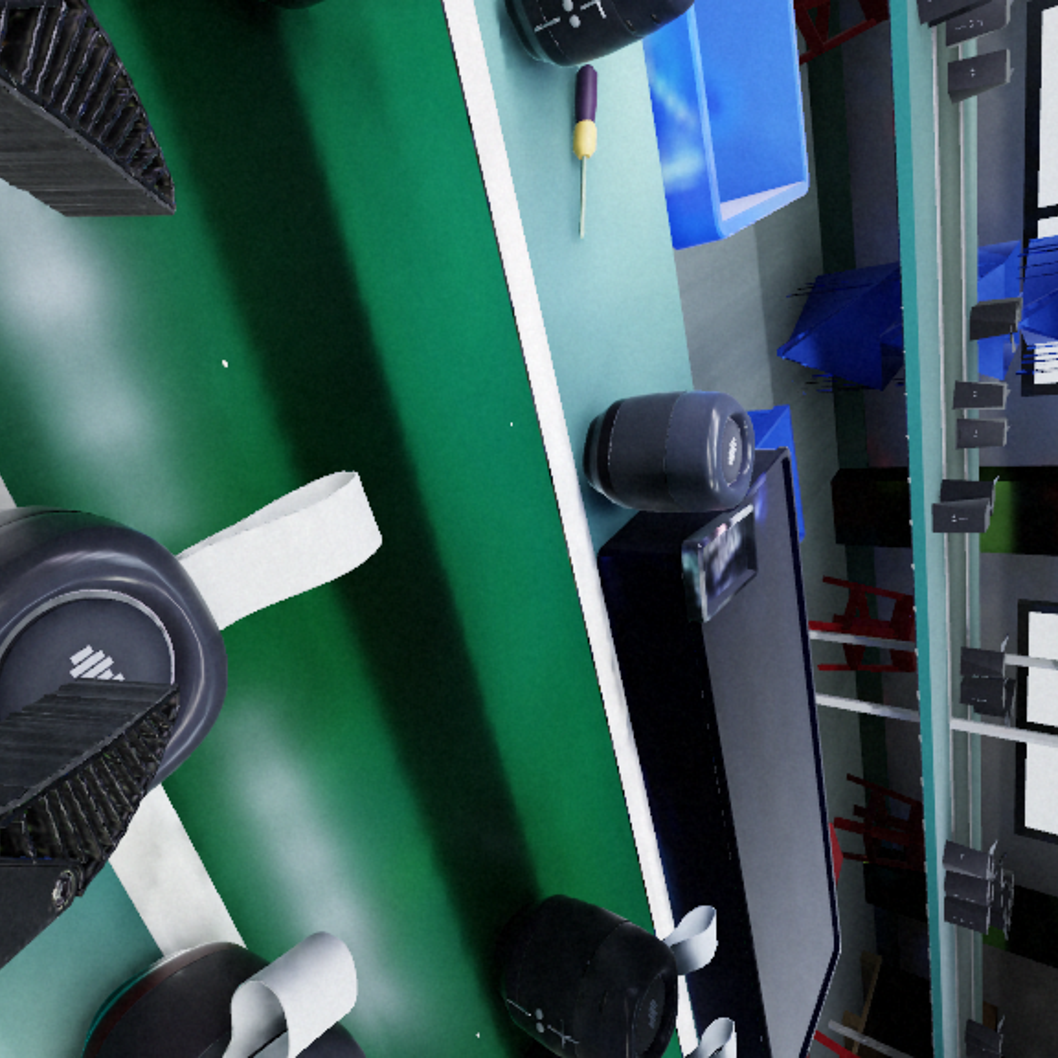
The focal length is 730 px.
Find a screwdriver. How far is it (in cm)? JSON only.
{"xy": [585, 136], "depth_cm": 69.3}
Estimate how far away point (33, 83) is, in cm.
11.4
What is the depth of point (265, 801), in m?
0.482
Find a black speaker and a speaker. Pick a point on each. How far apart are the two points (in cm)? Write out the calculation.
Black speaker: pixel (548, 948), depth ≈ 63.4 cm
Speaker: pixel (689, 432), depth ≈ 65.8 cm
Gap across the image ≈ 47.2 cm
Depth gap = 65.8 - 63.4 = 2.4 cm
Straight-line distance = √(gap across the image² + depth gap²) = √(47.2² + 2.4²) = 47.3 cm
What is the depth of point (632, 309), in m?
0.811
